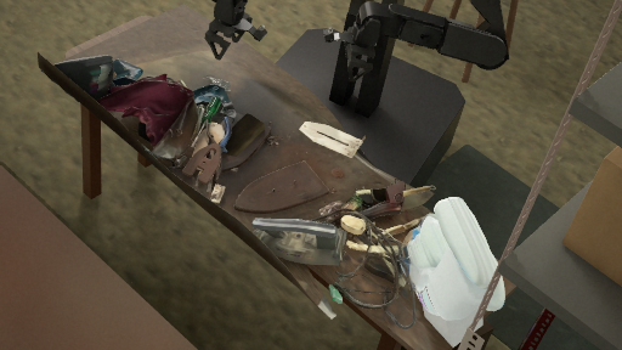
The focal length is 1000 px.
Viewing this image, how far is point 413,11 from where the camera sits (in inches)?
100.82

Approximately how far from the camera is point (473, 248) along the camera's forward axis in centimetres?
214.7

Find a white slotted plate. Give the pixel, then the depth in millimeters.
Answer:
(316, 136), 2674 millimeters

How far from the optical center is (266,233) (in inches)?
93.58

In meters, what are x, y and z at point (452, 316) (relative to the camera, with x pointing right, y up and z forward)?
(0.298, -0.298, 2.096)

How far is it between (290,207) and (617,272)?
0.911 m

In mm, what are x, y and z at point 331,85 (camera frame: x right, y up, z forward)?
(66, 293, 3268)

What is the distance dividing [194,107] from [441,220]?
782 millimetres

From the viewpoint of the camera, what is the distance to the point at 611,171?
67.28 inches

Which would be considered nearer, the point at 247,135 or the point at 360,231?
the point at 360,231

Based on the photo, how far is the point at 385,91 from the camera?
3287mm

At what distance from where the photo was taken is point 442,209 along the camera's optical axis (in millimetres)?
2166

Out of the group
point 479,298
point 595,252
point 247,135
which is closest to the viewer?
point 595,252

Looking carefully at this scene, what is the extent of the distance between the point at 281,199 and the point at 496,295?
596mm

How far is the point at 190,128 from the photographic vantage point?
2.559 meters

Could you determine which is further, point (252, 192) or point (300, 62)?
point (300, 62)

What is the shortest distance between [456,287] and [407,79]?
1.368m

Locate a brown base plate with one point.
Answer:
[258,141]

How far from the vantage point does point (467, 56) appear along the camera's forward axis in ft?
8.363

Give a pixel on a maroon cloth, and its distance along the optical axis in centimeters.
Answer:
[160,109], 251.0 centimeters
